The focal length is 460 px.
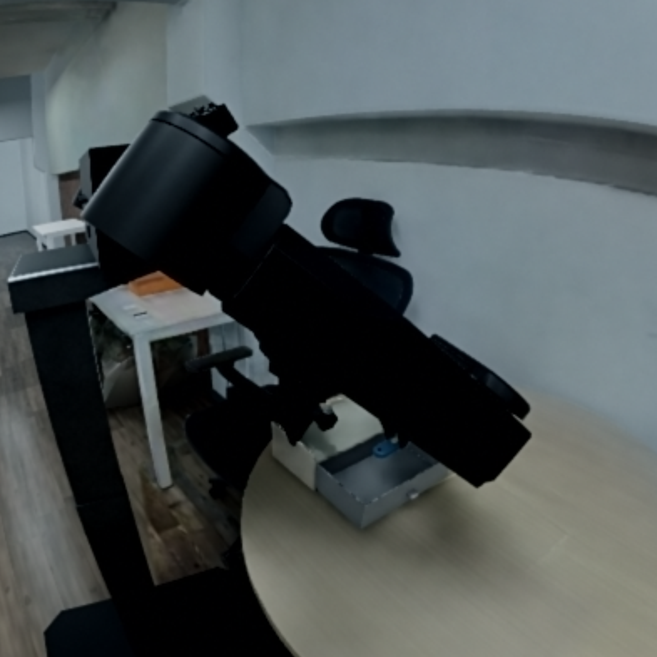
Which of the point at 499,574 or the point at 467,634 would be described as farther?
the point at 499,574

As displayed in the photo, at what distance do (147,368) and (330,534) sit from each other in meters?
1.142

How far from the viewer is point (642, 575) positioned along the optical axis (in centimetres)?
58.7

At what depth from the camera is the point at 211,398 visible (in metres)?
2.559

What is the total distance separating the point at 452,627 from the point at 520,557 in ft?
0.641

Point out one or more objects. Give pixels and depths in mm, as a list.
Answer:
- white desk (184,308): 1749 mm

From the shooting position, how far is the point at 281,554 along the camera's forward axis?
2.185 ft

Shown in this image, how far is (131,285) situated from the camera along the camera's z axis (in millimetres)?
1949

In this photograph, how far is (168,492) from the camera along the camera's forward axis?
1779 millimetres

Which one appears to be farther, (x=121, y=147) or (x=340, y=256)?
(x=340, y=256)

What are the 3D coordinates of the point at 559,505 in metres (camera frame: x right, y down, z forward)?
(0.463, 0.332, 0.774)

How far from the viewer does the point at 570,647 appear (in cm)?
48.1

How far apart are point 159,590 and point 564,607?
3.370 feet

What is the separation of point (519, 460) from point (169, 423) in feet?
6.162

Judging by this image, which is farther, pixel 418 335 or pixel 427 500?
pixel 427 500

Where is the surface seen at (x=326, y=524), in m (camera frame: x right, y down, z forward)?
(0.002, 0.335, 0.736)

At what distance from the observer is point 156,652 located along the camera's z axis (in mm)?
660

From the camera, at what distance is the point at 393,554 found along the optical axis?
26.53 inches
